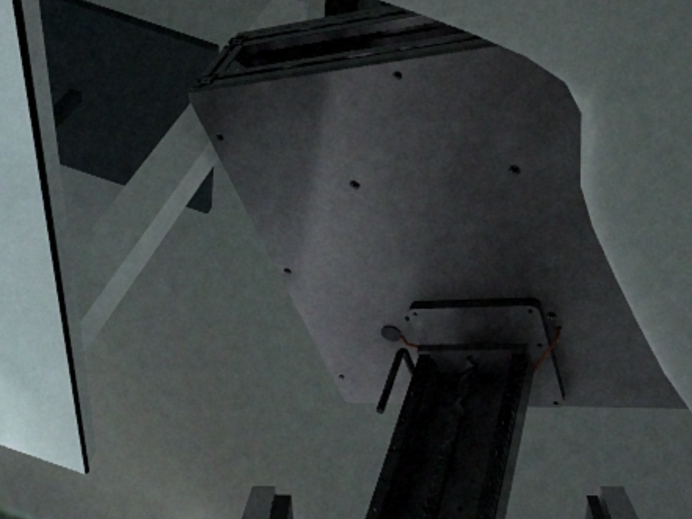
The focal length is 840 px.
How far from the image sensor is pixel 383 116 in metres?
0.89

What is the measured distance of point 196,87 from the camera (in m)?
0.96

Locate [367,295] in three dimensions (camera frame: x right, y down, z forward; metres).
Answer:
(0.028, 0.047, 1.089)

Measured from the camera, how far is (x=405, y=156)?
919 millimetres

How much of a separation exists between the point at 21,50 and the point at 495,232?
585 millimetres

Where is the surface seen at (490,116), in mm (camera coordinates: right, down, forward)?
(146, -145, 852)

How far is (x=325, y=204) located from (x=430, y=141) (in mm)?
168

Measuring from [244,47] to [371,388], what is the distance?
20.04 inches

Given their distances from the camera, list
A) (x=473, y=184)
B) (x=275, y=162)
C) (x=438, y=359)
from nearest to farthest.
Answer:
1. (x=473, y=184)
2. (x=275, y=162)
3. (x=438, y=359)

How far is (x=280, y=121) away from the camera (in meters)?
0.94

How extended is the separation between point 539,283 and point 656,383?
0.701 feet

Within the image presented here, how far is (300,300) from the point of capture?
3.729 ft

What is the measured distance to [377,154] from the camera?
3.049 ft

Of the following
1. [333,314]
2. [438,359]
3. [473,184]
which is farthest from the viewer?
[333,314]

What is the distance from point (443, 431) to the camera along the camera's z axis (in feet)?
3.24

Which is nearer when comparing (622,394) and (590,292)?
(590,292)

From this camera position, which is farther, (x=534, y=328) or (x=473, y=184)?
(x=534, y=328)

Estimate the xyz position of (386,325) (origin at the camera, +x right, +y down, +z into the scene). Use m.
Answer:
(0.054, 0.087, 1.118)

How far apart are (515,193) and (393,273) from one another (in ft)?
0.68

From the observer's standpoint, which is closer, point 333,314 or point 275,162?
point 275,162

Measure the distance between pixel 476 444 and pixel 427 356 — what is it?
0.439ft

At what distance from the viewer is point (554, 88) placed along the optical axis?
31.79 inches

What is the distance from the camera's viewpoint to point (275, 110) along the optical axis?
36.71 inches
